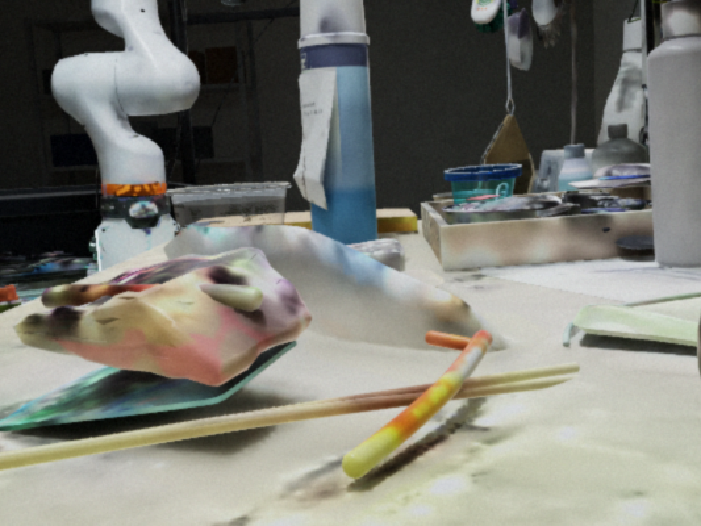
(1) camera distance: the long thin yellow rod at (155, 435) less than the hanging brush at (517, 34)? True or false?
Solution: True.
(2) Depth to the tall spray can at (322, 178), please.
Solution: 772 millimeters.
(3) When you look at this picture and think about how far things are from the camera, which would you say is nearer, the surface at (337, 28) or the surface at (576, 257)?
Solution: The surface at (576, 257).
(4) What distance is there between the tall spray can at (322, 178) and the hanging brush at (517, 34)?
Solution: 364 millimeters.
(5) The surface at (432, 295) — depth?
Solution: 364 millimeters.
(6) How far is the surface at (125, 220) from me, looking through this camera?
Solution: 1437 millimeters.
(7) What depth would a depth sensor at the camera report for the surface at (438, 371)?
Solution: 358 millimeters.
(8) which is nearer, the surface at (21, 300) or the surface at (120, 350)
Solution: The surface at (120, 350).
